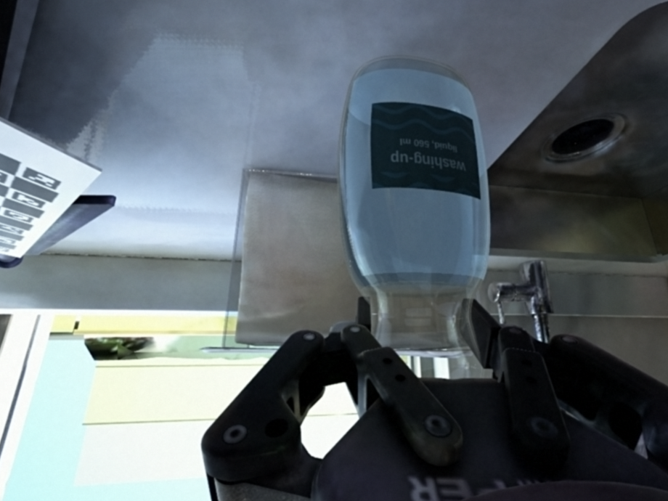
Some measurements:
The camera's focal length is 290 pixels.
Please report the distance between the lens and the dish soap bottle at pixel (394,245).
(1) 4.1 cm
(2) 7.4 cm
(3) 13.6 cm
3
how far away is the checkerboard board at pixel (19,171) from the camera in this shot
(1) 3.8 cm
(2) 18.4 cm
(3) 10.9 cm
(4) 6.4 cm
2
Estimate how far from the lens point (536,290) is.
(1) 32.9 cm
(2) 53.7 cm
2
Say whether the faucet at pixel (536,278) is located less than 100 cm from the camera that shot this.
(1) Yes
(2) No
1
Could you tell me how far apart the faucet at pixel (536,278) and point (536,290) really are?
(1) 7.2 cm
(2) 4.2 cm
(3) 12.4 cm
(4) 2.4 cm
4
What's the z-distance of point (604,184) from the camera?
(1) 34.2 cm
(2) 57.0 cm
2
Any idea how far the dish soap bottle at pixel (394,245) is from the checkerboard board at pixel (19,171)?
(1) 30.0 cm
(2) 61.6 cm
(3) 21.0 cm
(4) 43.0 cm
3
